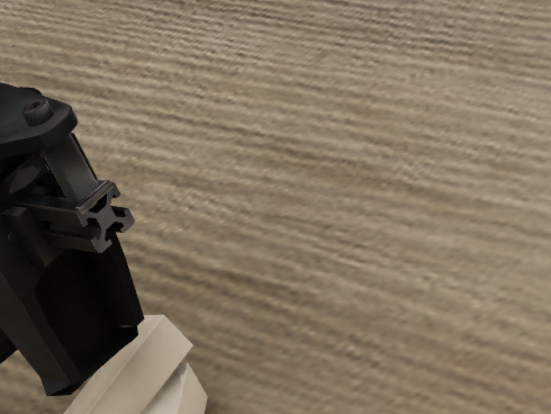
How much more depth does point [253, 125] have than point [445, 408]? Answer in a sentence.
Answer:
Point [253, 125] is more remote from the camera than point [445, 408] by 13.7 cm.
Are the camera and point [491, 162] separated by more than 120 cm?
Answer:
no
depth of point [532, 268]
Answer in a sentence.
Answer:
The range from the camera to point [532, 268] is 83.4 cm.
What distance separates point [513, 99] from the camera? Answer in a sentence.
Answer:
The range from the camera to point [513, 99] is 89.7 cm.
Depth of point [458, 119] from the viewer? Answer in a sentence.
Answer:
In this image, the depth of point [458, 119] is roughly 90.0 cm.
